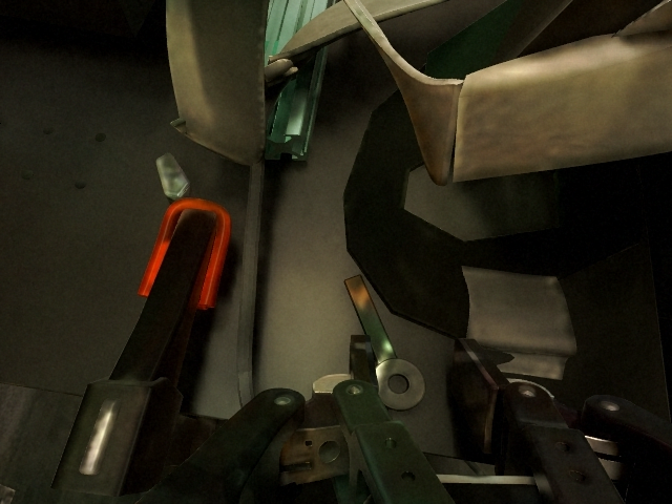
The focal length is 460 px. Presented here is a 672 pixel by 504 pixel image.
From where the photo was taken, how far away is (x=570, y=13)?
9.3 centimetres

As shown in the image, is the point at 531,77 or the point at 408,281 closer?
the point at 531,77

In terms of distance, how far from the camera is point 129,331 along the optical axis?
0.184 meters

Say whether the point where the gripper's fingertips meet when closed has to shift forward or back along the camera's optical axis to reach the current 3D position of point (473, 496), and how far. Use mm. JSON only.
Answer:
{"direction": "back", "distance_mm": 82}

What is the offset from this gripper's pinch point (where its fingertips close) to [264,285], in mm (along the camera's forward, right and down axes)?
(25, -57, -26)

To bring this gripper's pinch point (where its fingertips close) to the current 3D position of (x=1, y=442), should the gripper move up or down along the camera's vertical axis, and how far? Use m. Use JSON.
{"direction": "down", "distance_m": 0.344}

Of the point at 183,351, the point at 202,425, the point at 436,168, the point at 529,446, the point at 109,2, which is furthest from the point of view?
the point at 202,425

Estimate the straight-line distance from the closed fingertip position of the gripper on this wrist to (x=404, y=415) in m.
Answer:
0.023

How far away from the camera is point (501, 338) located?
182 millimetres

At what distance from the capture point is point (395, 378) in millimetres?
180

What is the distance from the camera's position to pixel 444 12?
0.873 feet

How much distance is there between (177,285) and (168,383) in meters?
0.034

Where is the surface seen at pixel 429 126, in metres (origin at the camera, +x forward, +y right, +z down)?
(0.124, 0.025, -0.034)

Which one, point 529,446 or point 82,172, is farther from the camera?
point 82,172

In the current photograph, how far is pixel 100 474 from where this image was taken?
0.402 feet

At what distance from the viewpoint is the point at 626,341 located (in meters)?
0.190

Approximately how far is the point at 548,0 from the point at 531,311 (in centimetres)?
12.3

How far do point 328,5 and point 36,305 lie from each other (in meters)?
0.195

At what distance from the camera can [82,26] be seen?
0.195 m

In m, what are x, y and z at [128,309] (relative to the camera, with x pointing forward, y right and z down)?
(0.187, -0.085, 0.023)

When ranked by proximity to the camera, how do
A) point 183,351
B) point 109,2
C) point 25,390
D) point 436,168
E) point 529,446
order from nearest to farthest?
point 529,446 < point 436,168 < point 183,351 < point 109,2 < point 25,390

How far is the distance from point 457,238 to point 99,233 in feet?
0.514

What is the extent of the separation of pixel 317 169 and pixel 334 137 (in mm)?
21

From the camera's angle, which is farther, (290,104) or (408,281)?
(290,104)

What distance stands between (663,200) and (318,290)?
0.172 meters

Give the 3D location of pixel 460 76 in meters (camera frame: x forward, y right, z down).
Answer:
(0.208, 0.056, -0.080)

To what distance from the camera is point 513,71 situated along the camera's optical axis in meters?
0.104
